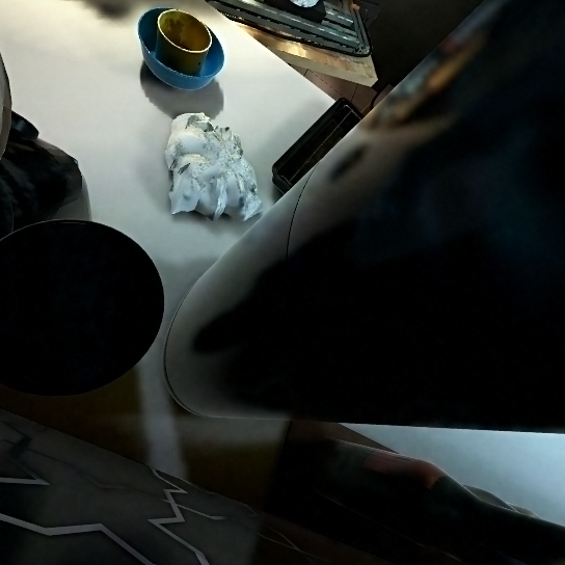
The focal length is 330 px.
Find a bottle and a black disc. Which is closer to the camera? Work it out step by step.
Bottle: pixel (434, 512), depth ~ 24.1 cm
Black disc: pixel (83, 314), depth ~ 16.2 cm
Depths: 16.2 < 24.1
Closer to the camera: black disc
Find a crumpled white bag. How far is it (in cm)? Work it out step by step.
Location: (232, 187)
Opposite edges: (168, 172), (249, 163)
Span in the image = sqrt((249 - 168)**2 + (172 - 163)**2) = 81 px
True span ~ 10.4 cm
Depth = focal length * true span / span in the image = 330 * 10.4 / 81 = 42.4 cm
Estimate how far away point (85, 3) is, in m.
0.454
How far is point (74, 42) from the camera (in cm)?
42.8
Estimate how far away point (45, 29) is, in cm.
41.6
